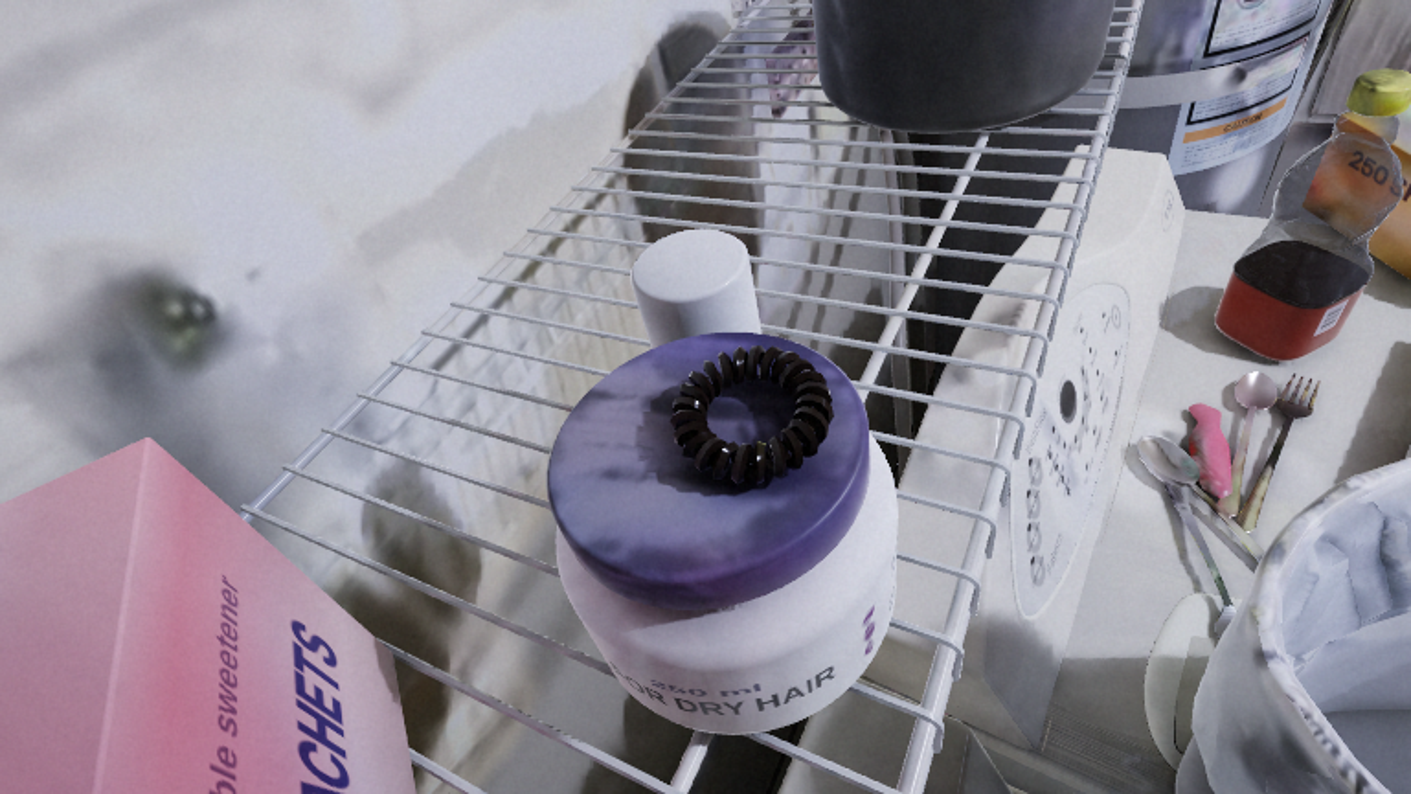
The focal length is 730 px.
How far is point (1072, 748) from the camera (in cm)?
48.3
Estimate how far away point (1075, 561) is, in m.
0.552
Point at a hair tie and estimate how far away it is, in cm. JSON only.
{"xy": [801, 431], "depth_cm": 18.1}
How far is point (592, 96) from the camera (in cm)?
50.6
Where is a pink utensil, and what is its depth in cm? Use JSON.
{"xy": [1204, 449], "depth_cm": 60.8}
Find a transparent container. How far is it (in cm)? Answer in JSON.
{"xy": [1347, 192], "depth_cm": 55.9}
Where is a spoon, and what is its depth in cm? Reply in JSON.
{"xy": [1182, 465], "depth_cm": 60.7}
